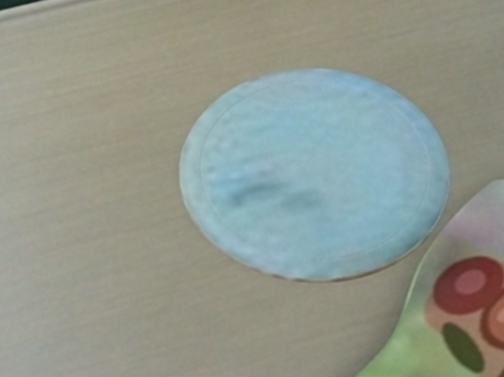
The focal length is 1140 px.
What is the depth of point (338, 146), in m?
0.33
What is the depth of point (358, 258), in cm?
30.5
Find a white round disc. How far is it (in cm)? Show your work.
Pixel: (341, 152)
Opposite edges: (179, 175), (450, 175)
Size in pixels = 450 - 179 = 271 px
Physical size ~ 7.7 cm
Distance from the camera = focal length * physical size / size in pixels = 1140 * 7.7 / 271 = 32.4 cm
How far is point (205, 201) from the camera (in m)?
0.32
